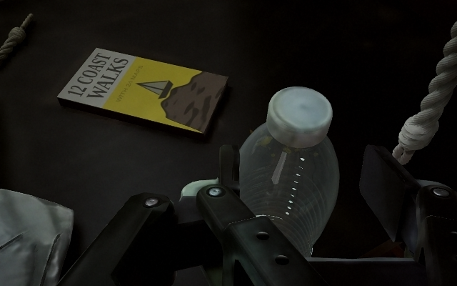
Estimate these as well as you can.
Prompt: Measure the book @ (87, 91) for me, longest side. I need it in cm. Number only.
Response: 17.6

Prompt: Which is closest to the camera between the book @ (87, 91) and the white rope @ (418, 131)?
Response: white rope

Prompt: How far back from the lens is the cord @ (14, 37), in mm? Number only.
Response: 512

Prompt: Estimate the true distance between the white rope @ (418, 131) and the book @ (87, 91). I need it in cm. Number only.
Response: 35.2

